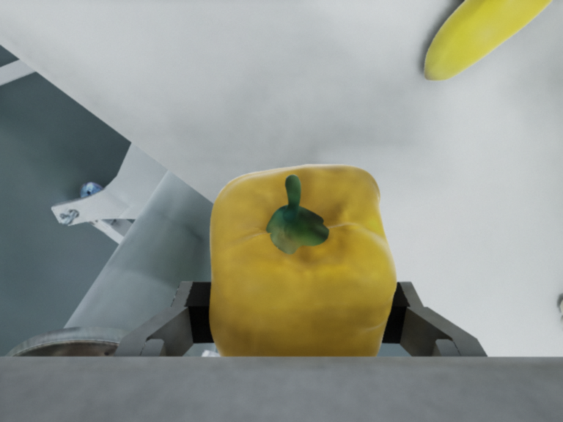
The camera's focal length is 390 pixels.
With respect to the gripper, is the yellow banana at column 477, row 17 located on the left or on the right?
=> Right.
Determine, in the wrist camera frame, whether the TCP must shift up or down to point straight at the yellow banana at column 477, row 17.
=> Up.
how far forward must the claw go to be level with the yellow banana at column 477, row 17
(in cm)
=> 9.0 cm.
